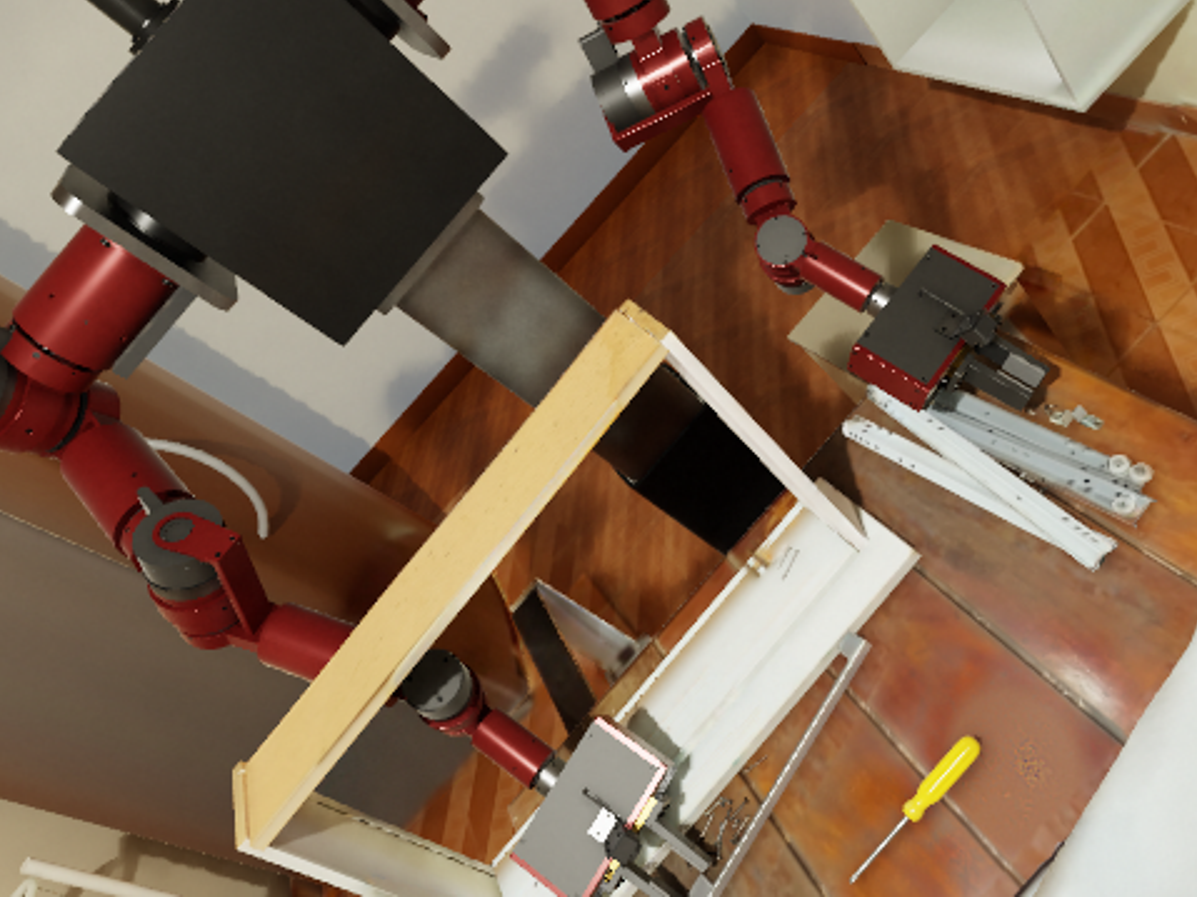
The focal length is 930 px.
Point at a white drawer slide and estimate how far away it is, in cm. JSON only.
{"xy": [938, 436], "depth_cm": 94.5}
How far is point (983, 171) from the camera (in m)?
2.363
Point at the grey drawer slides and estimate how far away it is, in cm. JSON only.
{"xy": [1073, 480], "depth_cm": 83.1}
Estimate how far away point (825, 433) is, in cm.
221.5
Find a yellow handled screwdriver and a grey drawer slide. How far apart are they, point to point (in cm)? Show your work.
Yellow handled screwdriver: at (915, 805), depth ≈ 75.7 cm
Grey drawer slide: at (1118, 470), depth ≈ 80.3 cm
Difference in the image plane ≈ 32.9 cm
Depth difference = 80.3 - 75.7 = 4.6 cm
Total distance = sqrt(difference in the image plane^2 + depth difference^2) = sqrt(32.9^2 + 4.6^2) = 33.2 cm
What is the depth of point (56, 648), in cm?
180.9
